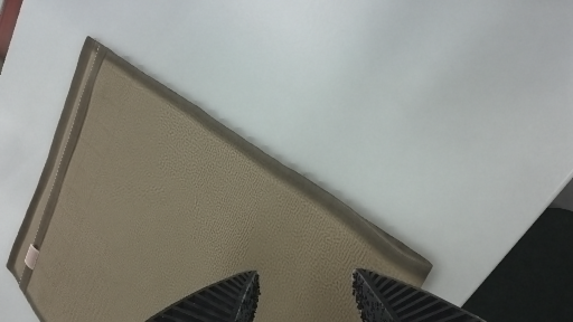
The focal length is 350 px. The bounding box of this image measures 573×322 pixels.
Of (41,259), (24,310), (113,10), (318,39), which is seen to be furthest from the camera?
(24,310)

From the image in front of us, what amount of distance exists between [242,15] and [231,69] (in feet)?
0.146

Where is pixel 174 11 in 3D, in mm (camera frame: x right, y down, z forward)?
(-103, -137, 317)

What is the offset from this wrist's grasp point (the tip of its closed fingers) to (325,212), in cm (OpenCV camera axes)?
(1.8, -1.4, 8.9)

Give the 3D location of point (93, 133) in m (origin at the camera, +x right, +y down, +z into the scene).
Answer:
(-0.206, -0.029, 0.368)

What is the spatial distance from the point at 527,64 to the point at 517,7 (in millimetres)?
32

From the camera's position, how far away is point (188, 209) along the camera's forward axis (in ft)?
0.977

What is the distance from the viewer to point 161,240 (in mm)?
314

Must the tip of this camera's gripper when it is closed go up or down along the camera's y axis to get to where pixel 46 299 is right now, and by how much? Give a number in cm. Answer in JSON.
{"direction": "down", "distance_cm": 11.4}

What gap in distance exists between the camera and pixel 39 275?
41.5cm

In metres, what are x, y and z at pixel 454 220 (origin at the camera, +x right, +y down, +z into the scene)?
(0.098, 0.035, 0.202)

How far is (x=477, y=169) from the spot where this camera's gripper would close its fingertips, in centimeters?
12.1

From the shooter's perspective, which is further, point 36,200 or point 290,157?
point 36,200

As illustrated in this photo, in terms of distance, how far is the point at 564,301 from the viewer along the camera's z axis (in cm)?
53.7

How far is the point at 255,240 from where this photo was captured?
0.867ft

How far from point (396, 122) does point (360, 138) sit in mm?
25

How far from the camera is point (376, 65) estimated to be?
8.87 inches

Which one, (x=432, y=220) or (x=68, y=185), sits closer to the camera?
(x=432, y=220)

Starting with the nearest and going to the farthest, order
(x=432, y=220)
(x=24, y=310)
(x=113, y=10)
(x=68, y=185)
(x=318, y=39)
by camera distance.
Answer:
(x=432, y=220) < (x=318, y=39) < (x=113, y=10) < (x=68, y=185) < (x=24, y=310)

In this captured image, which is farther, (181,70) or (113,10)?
(113,10)

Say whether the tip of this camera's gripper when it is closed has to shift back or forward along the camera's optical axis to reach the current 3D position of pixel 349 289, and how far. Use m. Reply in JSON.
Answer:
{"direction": "forward", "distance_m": 0.081}

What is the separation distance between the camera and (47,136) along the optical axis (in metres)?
0.421

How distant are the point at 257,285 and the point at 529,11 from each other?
0.198 m

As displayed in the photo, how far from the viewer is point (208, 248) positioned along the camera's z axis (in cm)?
28.6

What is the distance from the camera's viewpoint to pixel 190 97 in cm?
30.5

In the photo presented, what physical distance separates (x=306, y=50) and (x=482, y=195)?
149mm

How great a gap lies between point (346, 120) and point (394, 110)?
32 millimetres
